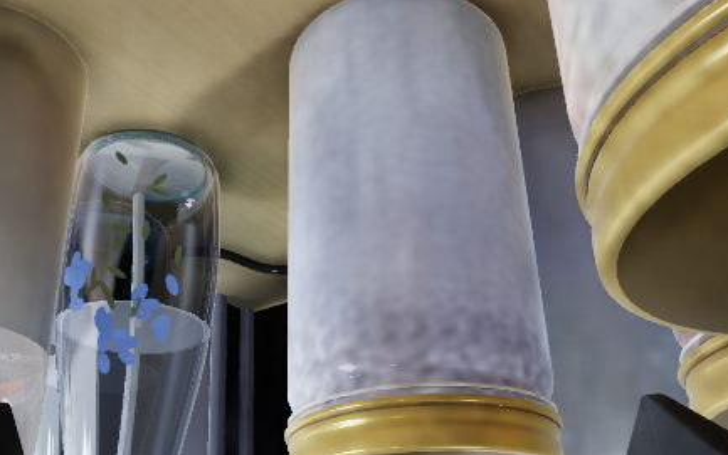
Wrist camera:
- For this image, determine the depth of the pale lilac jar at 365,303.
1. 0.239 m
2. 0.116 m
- 1
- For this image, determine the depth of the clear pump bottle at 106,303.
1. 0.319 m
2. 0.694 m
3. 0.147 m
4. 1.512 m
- 1
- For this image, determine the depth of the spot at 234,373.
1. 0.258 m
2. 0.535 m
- 2
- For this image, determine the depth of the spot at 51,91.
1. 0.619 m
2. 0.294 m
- 2
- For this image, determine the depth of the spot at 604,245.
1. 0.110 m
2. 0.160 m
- 1
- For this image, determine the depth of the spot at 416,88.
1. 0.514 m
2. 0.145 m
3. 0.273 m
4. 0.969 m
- 3
